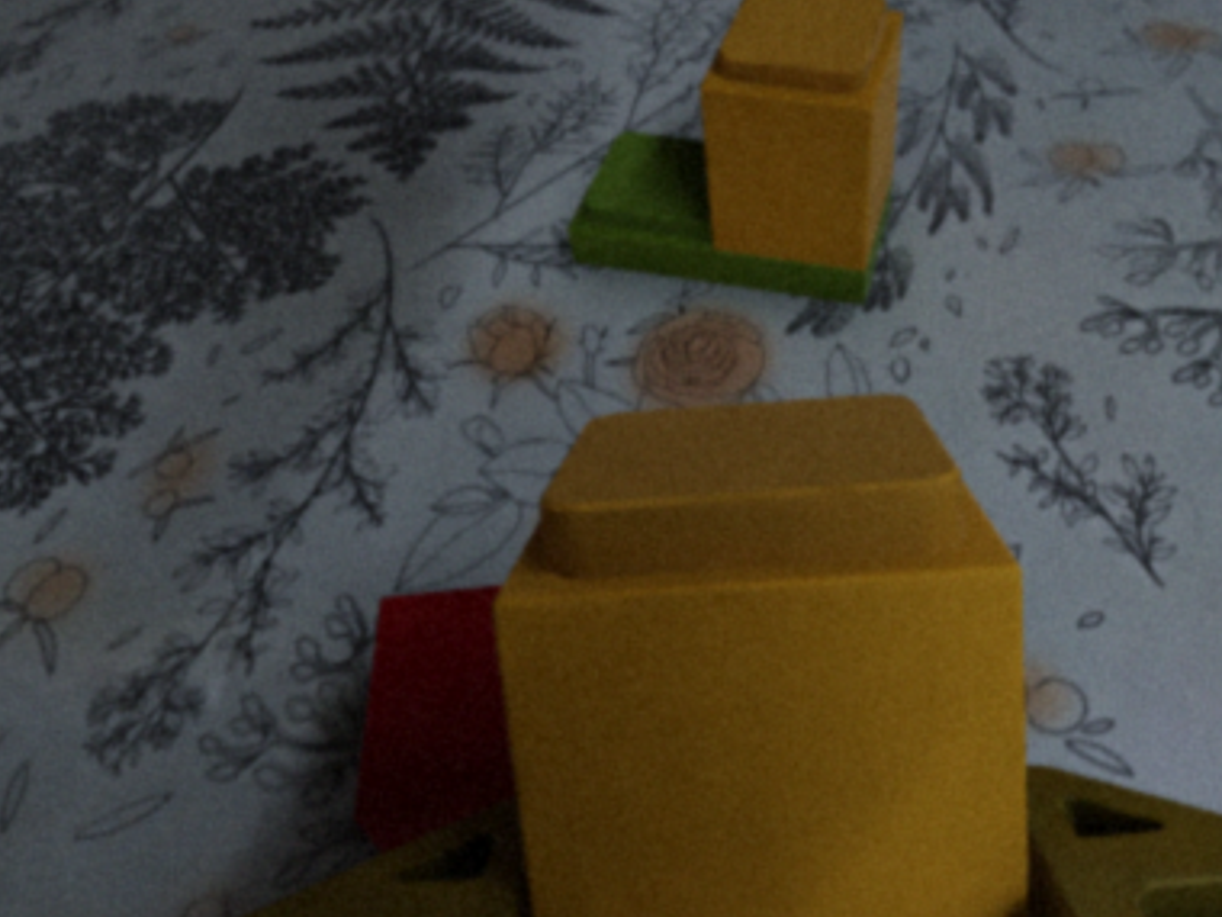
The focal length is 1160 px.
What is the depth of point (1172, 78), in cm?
28.6
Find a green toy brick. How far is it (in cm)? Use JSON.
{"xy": [625, 201], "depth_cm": 24.1}
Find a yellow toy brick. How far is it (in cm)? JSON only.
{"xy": [654, 638], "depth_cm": 6.9}
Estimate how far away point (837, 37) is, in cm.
20.8
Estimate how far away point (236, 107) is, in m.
0.294
